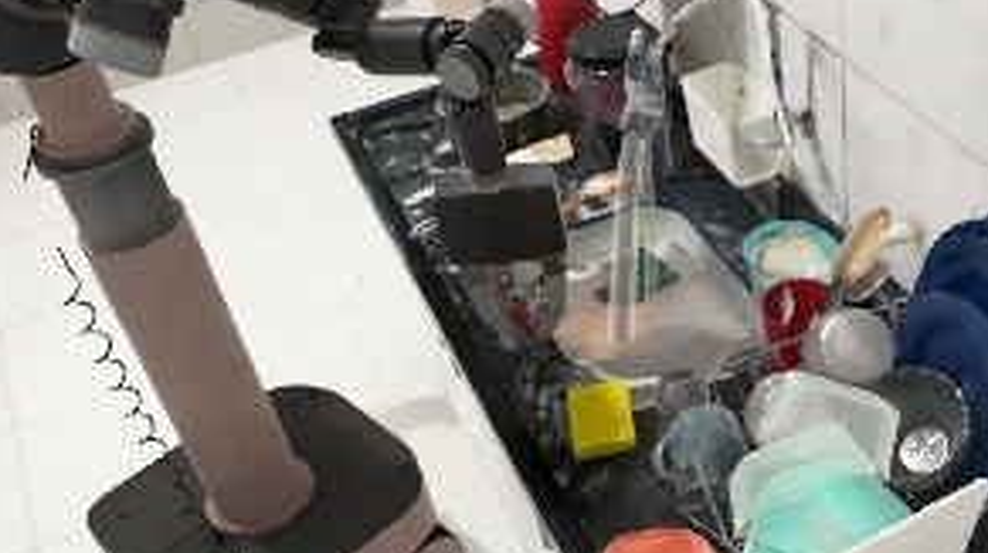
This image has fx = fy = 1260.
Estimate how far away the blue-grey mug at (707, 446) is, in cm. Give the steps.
Real size ≈ 8.9 cm
Edge pixels: (675, 479), (736, 419)
Apparent size = √((736 - 675)² + (479 - 419)²) = 86 px
Depth = focal length × real size / apparent size = 1260 × 8.9 / 86 = 130.4 cm
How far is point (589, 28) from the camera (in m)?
1.94
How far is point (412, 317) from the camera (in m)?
2.98
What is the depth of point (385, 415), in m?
2.73
